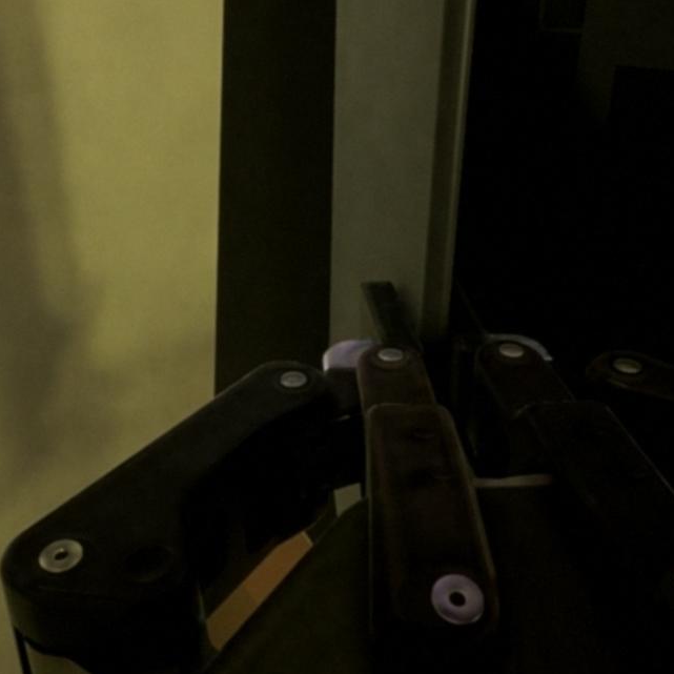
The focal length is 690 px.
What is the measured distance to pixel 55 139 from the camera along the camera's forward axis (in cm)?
109.8

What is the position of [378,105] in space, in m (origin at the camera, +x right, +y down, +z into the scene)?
(0.012, -0.065, 0.189)

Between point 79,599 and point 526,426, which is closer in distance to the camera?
point 79,599

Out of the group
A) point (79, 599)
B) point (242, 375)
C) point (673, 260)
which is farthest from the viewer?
point (242, 375)

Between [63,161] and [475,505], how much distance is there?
3.878 ft

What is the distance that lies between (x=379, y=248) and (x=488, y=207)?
0.317 feet

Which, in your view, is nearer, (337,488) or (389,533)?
(389,533)

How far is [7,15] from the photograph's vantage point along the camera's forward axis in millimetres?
986

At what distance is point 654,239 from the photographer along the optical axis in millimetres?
218

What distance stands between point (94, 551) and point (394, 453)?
0.127 feet

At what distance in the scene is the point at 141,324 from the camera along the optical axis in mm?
1324

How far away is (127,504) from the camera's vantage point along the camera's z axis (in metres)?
0.090

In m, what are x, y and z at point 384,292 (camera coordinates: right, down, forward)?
(0.011, -0.010, 0.159)

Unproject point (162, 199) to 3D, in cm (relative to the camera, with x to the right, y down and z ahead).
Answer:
(-32.6, -25.7, 124.4)

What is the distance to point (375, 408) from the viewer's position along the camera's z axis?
0.334 feet

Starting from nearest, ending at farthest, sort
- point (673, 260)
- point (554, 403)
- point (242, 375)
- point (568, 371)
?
point (554, 403)
point (568, 371)
point (673, 260)
point (242, 375)

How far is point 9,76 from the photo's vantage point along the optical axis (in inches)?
40.23

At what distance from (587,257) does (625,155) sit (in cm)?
3.8

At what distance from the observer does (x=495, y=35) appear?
0.248m

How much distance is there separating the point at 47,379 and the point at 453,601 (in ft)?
4.308

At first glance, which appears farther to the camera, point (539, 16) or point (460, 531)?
point (539, 16)

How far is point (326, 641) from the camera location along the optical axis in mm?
76

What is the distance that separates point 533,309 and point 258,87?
0.886 feet
